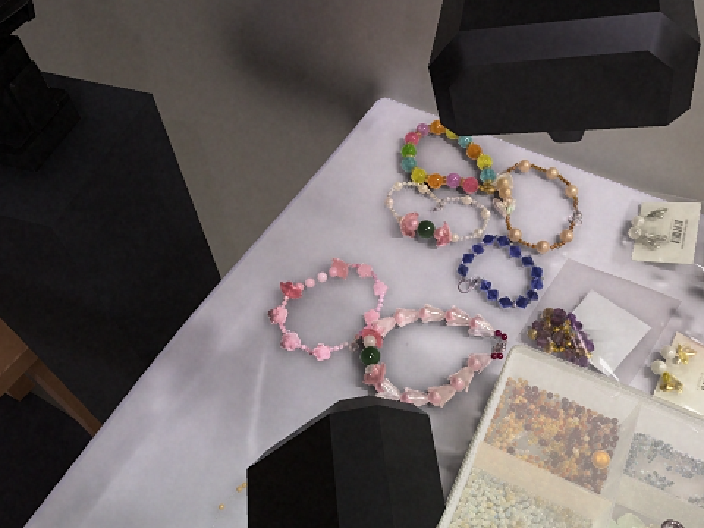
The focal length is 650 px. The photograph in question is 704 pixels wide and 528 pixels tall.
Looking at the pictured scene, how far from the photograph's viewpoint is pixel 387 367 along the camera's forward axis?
36.9cm

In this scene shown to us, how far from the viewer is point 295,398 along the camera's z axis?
361 mm

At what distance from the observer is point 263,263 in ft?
1.365

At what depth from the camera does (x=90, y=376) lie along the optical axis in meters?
0.684

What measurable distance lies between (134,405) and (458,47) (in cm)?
28.8

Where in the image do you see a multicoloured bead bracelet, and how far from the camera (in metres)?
(452, 179), 0.438 metres

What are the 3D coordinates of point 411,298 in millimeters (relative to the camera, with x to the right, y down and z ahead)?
(37, 21, 395)

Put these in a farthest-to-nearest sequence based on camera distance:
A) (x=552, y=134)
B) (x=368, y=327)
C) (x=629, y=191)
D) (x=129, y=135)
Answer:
(x=129, y=135), (x=629, y=191), (x=368, y=327), (x=552, y=134)

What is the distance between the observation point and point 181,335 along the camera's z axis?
38.8cm

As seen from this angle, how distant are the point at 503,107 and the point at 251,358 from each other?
0.258 m

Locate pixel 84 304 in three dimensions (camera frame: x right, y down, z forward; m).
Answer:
(-0.214, 0.032, 0.534)

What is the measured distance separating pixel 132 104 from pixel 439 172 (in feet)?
0.805

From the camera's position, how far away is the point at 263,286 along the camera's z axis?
1.331ft

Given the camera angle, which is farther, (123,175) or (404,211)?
(123,175)

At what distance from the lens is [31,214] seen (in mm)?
451

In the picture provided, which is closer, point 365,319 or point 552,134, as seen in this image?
point 552,134

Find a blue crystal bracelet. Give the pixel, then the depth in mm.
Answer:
(503, 239), 408 mm

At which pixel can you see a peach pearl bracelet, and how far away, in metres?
(503,179), 0.435 metres

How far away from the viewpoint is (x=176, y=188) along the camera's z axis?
1.937 ft

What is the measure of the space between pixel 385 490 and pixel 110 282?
0.421 m
